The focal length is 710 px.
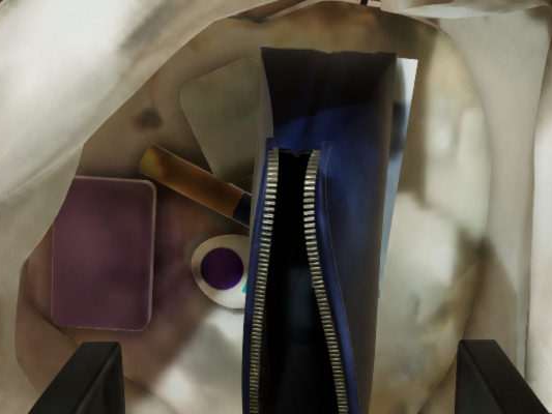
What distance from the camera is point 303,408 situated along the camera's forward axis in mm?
350

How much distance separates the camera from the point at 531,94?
320mm

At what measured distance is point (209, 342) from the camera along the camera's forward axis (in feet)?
1.269

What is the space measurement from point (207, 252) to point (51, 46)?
21.7cm

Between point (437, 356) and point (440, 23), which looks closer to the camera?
point (440, 23)

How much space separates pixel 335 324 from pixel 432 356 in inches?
7.05

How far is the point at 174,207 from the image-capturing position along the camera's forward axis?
0.375 metres

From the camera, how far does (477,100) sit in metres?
0.369

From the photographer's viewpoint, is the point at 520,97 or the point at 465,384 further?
the point at 520,97

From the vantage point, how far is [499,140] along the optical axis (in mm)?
360

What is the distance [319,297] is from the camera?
0.219m

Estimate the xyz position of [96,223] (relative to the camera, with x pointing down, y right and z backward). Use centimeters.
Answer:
(0.8, -8.9, -35.6)

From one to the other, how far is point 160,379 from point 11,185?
0.844ft

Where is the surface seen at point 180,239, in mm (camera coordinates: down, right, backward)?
(17, -51, -378)

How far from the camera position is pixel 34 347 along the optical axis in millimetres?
365

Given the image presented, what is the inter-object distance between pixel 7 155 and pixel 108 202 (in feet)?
0.675

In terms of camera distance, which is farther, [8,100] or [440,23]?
[440,23]

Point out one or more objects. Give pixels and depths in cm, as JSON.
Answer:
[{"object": "orange-brown lip balm", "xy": [191, 181], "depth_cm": 35.7}, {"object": "purple rounded block", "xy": [117, 261], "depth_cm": 35.9}, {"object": "dark blue pouch", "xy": [325, 98], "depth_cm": 24.3}]
